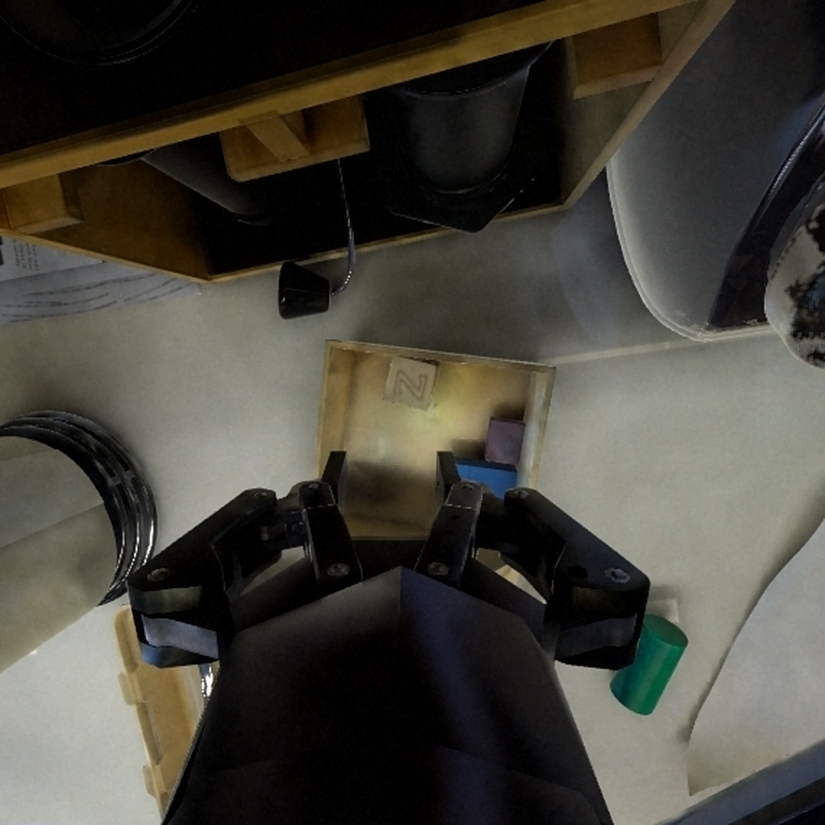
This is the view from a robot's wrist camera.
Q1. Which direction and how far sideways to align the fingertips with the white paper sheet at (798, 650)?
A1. Right 27.6 centimetres

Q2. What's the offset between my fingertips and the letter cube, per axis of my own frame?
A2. Right 1.4 centimetres, then up 2.8 centimetres, then forward 8.0 centimetres

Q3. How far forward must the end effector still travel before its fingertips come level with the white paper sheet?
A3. 4.6 centimetres

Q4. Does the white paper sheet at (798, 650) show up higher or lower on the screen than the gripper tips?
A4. Lower

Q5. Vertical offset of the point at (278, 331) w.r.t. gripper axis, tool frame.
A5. Up 4.8 centimetres

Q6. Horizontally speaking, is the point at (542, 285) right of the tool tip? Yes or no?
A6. Yes

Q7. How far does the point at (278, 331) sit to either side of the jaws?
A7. Left 8.3 centimetres

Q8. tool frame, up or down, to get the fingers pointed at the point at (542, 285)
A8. Up

